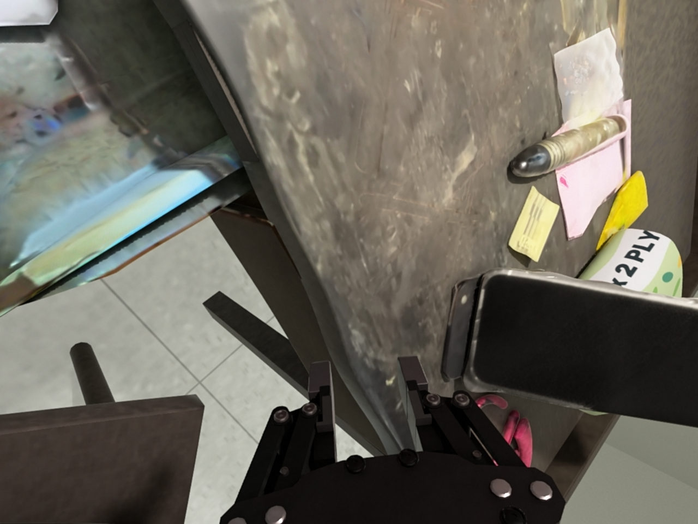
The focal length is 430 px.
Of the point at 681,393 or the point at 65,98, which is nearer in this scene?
the point at 65,98

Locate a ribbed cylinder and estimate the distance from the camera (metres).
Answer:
(618,126), 0.333 metres

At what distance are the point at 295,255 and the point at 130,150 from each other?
100mm

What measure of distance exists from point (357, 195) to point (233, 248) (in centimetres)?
11.4

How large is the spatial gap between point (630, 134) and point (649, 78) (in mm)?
54

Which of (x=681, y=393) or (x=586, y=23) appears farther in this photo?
(x=586, y=23)

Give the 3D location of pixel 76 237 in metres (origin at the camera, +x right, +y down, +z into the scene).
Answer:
(-0.116, -0.011, 0.181)

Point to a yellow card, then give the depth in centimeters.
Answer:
(529, 224), 30.3 centimeters

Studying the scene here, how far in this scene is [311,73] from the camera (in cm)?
17.8

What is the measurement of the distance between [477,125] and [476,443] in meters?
0.18

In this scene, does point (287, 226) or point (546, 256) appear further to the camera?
point (546, 256)

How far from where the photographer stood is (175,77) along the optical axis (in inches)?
9.03

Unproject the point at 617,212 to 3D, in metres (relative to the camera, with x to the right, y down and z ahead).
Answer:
(0.249, -0.046, 0.395)

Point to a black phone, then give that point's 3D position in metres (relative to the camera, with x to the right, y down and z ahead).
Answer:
(643, 360), at (0.182, 0.061, 0.263)

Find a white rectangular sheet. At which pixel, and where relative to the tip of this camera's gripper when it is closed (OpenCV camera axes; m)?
(595,65), offset (0.169, -0.187, 0.124)

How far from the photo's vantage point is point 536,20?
0.867 feet

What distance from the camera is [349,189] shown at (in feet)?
0.67

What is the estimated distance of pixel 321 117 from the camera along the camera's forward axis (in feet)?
0.61

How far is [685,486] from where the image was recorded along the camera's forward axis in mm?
1469

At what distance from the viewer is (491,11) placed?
0.24m

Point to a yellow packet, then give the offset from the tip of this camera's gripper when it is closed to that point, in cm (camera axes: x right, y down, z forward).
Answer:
[632,201], offset (26.0, -10.3, 22.1)

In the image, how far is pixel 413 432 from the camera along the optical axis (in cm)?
15.2
